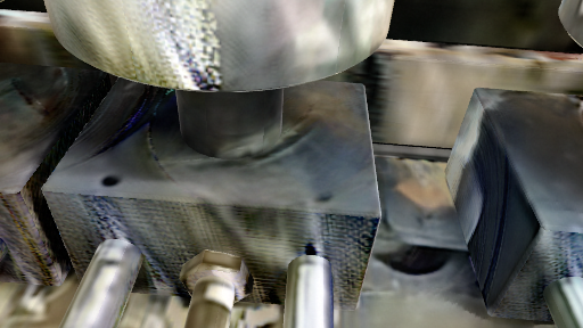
Question: Does the surface at (249, 111) appear closer to the camera than the surface at (286, 5) in this picture?
Answer: no

Question: Does the surface at (101, 89) appear closer to the camera than the surface at (227, 165) in this picture?
Answer: no

Question: Does the surface at (145, 206) appear closer to the camera than the surface at (105, 40) in this picture?
Answer: no

Question: What's the spatial distance between the surface at (249, 111) and the surface at (257, 265)? Round it. Don't use digits.
Answer: four centimetres

Question: How far away from the viewer does the surface at (257, 265) sit? Round it. Don't use digits.
Answer: twelve centimetres

Question: How far is the surface at (101, 89) from the surface at (145, 206)? Round it. Don't use digits.
Answer: six centimetres

